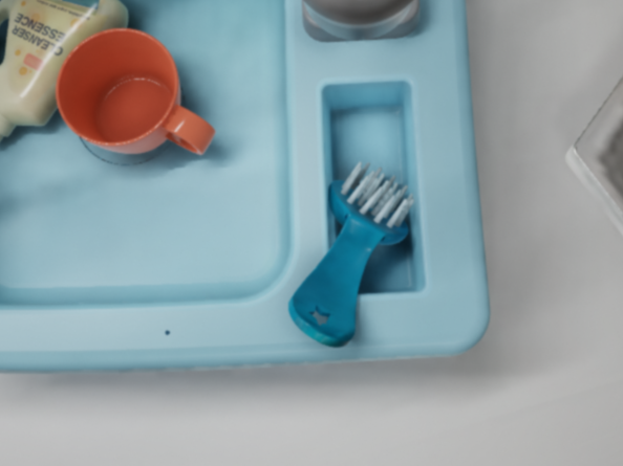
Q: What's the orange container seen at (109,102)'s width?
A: approx. 5.3 cm
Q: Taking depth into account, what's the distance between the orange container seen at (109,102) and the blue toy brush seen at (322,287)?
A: approx. 16.2 cm
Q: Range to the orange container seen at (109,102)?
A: approx. 48.3 cm
